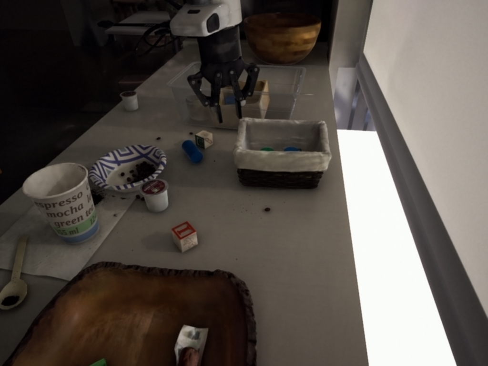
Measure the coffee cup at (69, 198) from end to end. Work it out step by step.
Actual size ≈ 13.2 cm
Opposite edges: (44, 167), (97, 233)
Size in pixels = √((97 - 44)² + (233 - 167)²) = 85 px
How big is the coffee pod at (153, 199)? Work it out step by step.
Actual size ≈ 6.1 cm
Opposite edges: (153, 178), (153, 212)
Size in pixels = 212 - 178 = 34 px
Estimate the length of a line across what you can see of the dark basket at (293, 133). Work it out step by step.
Actual size ≈ 17.8 cm
Opposite edges: (232, 151), (331, 156)
Size in pixels = √((331 - 232)² + (156 - 151)²) = 99 px
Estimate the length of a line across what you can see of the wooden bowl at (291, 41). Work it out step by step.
Actual size ≈ 26.5 cm
Opposite edges: (246, 39), (316, 39)
Size in pixels = 316 - 246 = 70 px
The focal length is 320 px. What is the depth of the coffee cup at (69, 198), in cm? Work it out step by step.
Distance from the camera = focal length × actual size / size in pixels = 320 × 13.2 / 85 = 49.7 cm
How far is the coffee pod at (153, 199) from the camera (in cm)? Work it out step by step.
Distance from the camera = focal length × actual size / size in pixels = 320 × 6.1 / 34 = 57.4 cm
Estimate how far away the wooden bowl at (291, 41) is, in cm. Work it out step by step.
Distance from the camera = focal length × actual size / size in pixels = 320 × 26.5 / 70 = 121.1 cm
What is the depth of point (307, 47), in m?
1.209
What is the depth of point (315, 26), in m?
1.170
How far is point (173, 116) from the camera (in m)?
0.913
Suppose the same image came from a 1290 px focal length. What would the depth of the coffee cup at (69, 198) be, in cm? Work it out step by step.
Distance from the camera = focal length × actual size / size in pixels = 1290 × 13.2 / 85 = 200.3 cm
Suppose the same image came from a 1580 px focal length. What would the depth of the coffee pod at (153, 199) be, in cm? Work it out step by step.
Distance from the camera = focal length × actual size / size in pixels = 1580 × 6.1 / 34 = 283.5 cm
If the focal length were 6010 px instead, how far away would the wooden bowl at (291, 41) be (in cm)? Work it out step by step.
Distance from the camera = focal length × actual size / size in pixels = 6010 × 26.5 / 70 = 2275.2 cm
